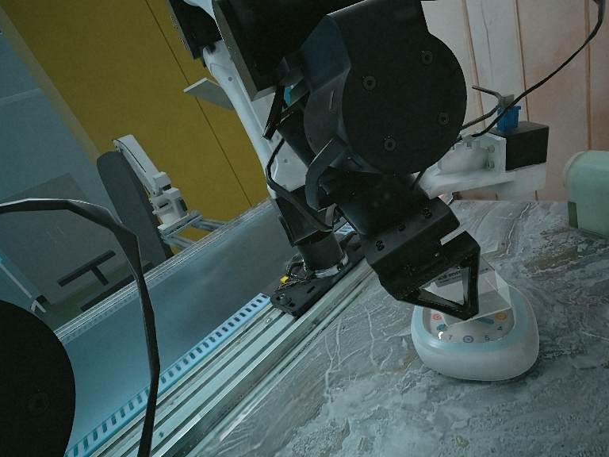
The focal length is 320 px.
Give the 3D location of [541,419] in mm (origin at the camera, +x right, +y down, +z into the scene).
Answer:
(169, 136, 220)

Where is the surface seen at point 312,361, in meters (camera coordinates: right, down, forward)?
(0.010, 0.148, 0.356)

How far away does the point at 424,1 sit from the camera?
49.8 cm

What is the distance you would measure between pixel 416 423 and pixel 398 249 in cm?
15.3

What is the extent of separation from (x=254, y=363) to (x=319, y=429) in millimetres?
134

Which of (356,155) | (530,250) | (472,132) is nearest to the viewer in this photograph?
(356,155)

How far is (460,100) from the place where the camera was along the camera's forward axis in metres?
0.14

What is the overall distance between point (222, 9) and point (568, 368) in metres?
0.35

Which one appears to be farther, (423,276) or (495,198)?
(495,198)

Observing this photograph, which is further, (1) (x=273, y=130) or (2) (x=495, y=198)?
(2) (x=495, y=198)

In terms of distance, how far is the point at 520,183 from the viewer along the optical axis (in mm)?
219

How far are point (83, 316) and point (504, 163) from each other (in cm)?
88.5

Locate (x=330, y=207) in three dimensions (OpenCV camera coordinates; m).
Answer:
(0.021, -0.016, 0.247)

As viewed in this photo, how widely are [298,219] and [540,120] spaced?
1.296ft

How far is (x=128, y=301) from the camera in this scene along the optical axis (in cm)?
72.9

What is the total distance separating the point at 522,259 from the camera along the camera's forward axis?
0.36 metres

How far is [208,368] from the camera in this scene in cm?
41.6

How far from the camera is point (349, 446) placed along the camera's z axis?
25.9 centimetres

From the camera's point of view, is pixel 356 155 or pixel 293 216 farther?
pixel 293 216

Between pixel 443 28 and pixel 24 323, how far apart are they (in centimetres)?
61.1

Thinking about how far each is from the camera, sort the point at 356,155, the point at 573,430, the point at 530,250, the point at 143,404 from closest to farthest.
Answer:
the point at 356,155
the point at 573,430
the point at 530,250
the point at 143,404

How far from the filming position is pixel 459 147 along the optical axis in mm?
223

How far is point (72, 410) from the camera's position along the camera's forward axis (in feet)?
0.31
